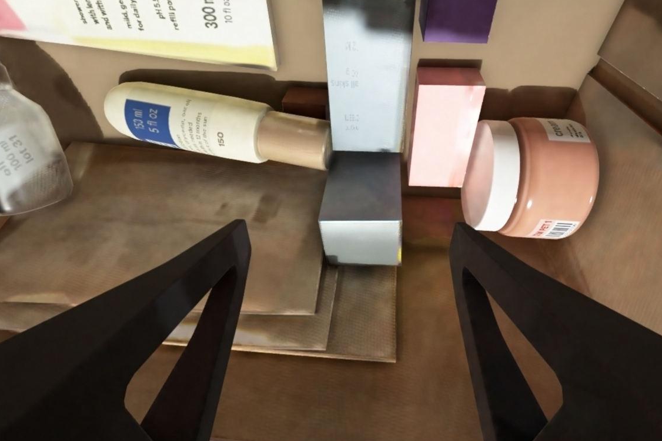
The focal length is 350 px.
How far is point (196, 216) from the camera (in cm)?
27.1
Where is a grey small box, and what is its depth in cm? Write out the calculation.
Pixel: (373, 240)
Endpoints: (320, 208), (401, 208)
Span in the image = 401 - 320 = 81 px
True span ≈ 5.3 cm
Distance from the camera = focal length * true span / span in the image = 350 * 5.3 / 81 = 22.9 cm
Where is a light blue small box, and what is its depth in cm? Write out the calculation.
Pixel: (383, 17)
Endpoints: (325, 55), (410, 57)
Span in the image = sqrt((410 - 325)^2 + (57 - 55)^2) = 85 px
True span ≈ 5.1 cm
Distance from the camera = focal length * true span / span in the image = 350 * 5.1 / 85 = 21.0 cm
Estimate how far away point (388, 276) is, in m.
0.257
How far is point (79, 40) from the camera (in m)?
0.250
